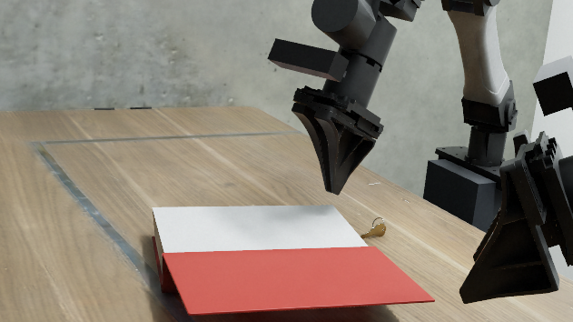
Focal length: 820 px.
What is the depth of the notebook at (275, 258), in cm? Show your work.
Physical size ≈ 24.0 cm
Opposite edges: (156, 262), (385, 256)
Apparent size = √((385 − 156)² + (262 − 256)²) = 229 px
Distance = focal length × physical size / apparent size = 820 × 24.0 / 229 = 85.9 cm
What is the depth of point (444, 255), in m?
1.022
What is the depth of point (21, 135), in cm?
133.9
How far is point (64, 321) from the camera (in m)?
0.763
